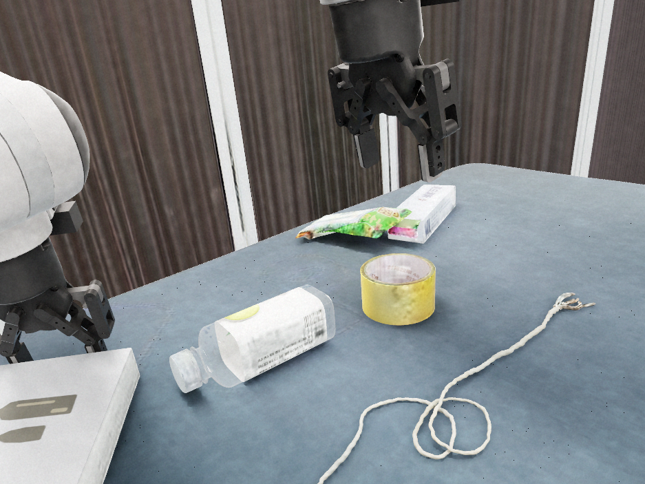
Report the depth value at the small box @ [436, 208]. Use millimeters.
822 mm.
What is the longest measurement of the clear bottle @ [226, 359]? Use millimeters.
159 mm.
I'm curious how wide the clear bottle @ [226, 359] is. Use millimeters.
69 mm.
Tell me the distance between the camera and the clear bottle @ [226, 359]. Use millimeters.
478 mm.
